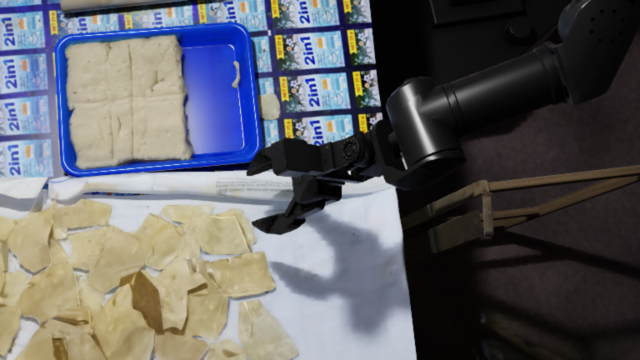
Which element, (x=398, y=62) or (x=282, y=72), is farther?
(x=398, y=62)

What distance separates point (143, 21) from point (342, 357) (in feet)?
2.194

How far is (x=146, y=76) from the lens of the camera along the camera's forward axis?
1.581 m

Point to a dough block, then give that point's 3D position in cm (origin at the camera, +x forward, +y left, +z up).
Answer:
(131,113), at (156.1, 31.4, 11.0)

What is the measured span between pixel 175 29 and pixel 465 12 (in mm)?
823

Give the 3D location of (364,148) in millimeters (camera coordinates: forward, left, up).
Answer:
(1263, -60, 42)

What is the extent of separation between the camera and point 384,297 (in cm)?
154.0

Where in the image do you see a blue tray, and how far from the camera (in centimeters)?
(230,118), 159.6 centimeters

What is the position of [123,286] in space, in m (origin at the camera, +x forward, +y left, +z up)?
(1.493, 0.312, -0.169)

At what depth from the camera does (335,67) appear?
1.640 metres

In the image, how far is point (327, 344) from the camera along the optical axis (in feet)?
4.969

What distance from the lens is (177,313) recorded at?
149.2cm

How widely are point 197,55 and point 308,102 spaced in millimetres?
209

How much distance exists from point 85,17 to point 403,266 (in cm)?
69.5

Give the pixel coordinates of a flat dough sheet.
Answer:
[237,274]

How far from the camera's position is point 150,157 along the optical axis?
60.91 inches

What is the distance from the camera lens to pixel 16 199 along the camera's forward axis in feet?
5.025

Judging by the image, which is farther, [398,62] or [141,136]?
[398,62]

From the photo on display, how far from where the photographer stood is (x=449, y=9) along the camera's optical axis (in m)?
2.162

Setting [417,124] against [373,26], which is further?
[373,26]
